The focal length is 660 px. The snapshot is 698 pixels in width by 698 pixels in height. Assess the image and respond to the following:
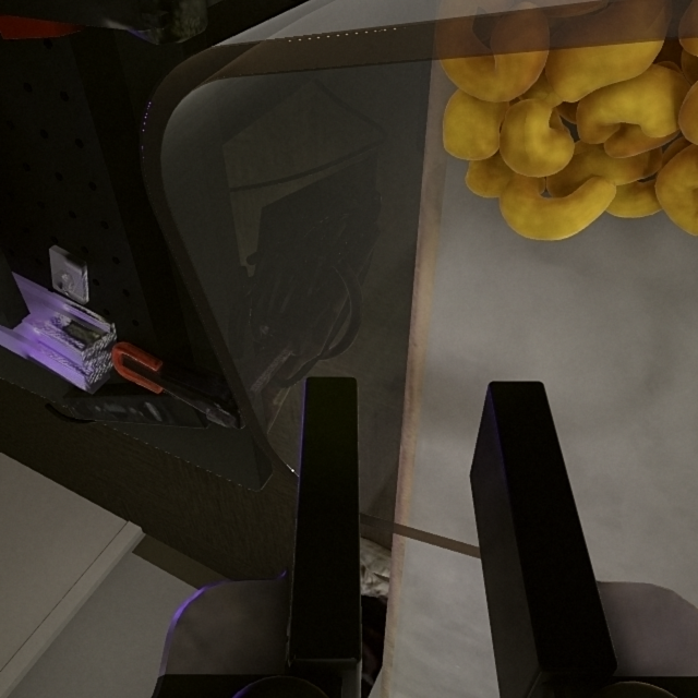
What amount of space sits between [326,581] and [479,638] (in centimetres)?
47.1

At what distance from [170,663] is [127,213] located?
0.337 m

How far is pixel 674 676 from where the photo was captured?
0.064 meters

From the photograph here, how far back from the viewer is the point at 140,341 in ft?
1.434

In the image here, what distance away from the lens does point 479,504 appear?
9.4cm

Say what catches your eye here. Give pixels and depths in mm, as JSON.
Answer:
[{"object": "puff", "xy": [543, 146], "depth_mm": 188}]

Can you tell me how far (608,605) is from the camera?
0.225 ft

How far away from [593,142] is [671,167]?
0.88 inches

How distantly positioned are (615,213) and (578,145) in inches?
0.99

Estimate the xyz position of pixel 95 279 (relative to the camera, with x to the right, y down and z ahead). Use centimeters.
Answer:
(-15.9, -4.3, 41.4)

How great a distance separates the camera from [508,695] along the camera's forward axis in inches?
2.96

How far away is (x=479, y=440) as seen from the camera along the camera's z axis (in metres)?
0.094

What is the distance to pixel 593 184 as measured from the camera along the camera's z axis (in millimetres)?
197

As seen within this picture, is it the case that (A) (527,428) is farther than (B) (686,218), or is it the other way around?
(B) (686,218)

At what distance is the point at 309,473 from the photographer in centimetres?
7.7

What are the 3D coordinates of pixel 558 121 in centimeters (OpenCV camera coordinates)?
(6.3, -6.8, 19.8)

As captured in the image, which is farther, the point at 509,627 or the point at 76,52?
the point at 76,52

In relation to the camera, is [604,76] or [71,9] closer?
[604,76]
